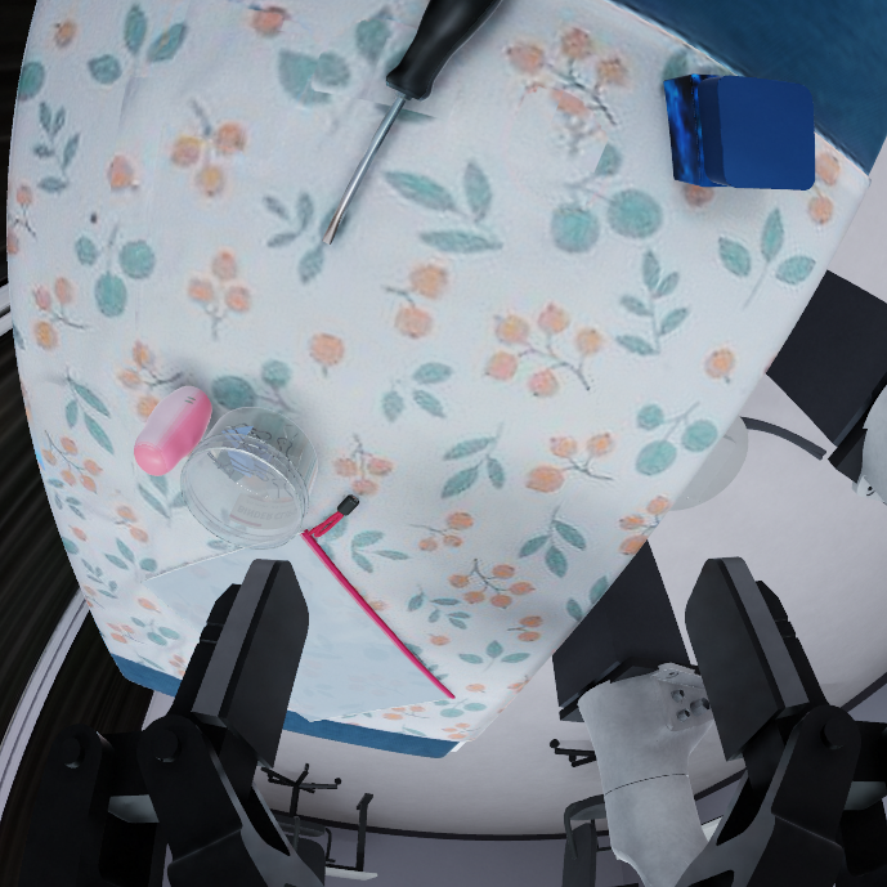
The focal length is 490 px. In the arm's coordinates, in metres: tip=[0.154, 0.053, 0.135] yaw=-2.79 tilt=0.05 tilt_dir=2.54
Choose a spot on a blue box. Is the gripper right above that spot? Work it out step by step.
Blue box: pixel (779, 121)
Going straight down, the gripper lands at: (476, 279)
Error right in the image ≈ 0.145 m
Error up in the image ≈ 0.114 m
Image right, in the arm's axes = (cos(yaw), sin(yaw)) = (cos(-2.79), sin(-2.79)) = (-0.939, -0.344)
Image up, in the arm's axes = (-sin(yaw), cos(yaw)) = (0.344, -0.939)
Move = error right * image right + error up * image up = 0.145 * (-0.939, -0.344) + 0.114 * (0.344, -0.939) = (-0.097, -0.157) m
New position = tip + move = (0.154, 0.053) + (-0.097, -0.157) = (0.057, -0.104) m
Length of the move = sqrt((-0.097)^2 + (-0.157)^2) = 0.185 m
Lined up (within 0.02 m)? 0.185 >= 0.02, so no
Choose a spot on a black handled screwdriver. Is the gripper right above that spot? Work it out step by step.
Black handled screwdriver: pixel (447, 10)
Going straight down, the gripper lands at: (476, 279)
Error right in the image ≈ -0.015 m
Error up in the image ≈ 0.155 m
Image right, in the arm's axes = (cos(yaw), sin(yaw)) = (cos(-2.79), sin(-2.79)) = (-0.939, -0.344)
Image up, in the arm's axes = (-sin(yaw), cos(yaw)) = (0.344, -0.939)
Move = error right * image right + error up * image up = -0.015 * (-0.939, -0.344) + 0.155 * (0.344, -0.939) = (0.067, -0.140) m
New position = tip + move = (0.154, 0.053) + (0.067, -0.140) = (0.221, -0.087) m
Length of the move = sqrt(0.067^2 + (-0.140)^2) = 0.155 m
Lined up (within 0.02 m)? 0.155 >= 0.02, so no
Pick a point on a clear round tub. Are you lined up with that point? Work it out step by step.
Clear round tub: pixel (298, 444)
Going straight down, the gripper lands at: (476, 279)
Error right in the image ≈ -0.125 m
Error up in the image ≈ -0.104 m
Image right, in the arm's axes = (cos(yaw), sin(yaw)) = (cos(-2.79), sin(-2.79)) = (-0.939, -0.344)
Image up, in the arm's axes = (-sin(yaw), cos(yaw)) = (0.344, -0.939)
Move = error right * image right + error up * image up = -0.125 * (-0.939, -0.344) + (-0.104) * (0.344, -0.939) = (0.082, 0.141) m
New position = tip + move = (0.154, 0.053) + (0.082, 0.141) = (0.236, 0.194) m
Length of the move = sqrt(0.082^2 + 0.141^2) = 0.163 m
Lined up (within 0.02 m)? 0.163 >= 0.02, so no
